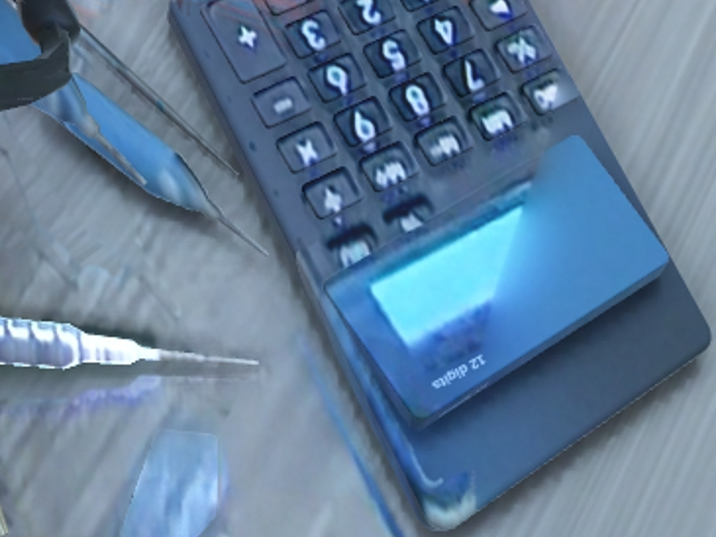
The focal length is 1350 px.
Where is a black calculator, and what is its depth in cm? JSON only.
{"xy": [550, 322], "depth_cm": 36.7}
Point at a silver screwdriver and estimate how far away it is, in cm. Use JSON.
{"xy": [48, 345], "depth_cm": 35.4}
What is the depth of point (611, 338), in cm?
38.1
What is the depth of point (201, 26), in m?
0.39
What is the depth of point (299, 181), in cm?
37.9
